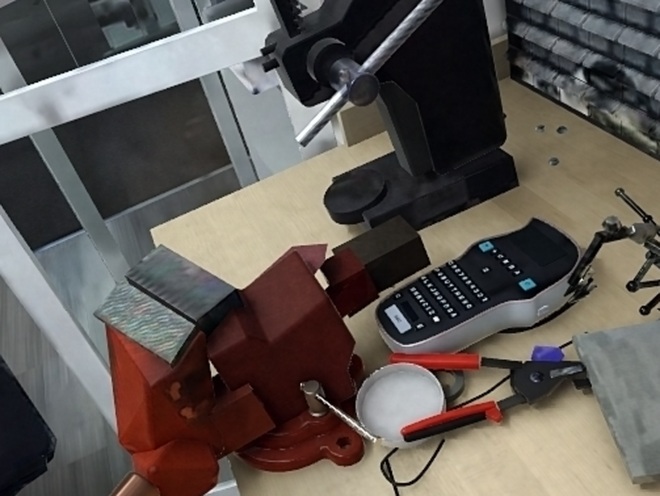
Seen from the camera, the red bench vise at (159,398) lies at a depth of twenty-one inches.
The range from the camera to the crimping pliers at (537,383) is twenty-three inches.
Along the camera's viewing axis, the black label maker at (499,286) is twenty-six inches out.
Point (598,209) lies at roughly thirty-one inches from the camera.
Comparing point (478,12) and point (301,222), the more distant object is point (301,222).
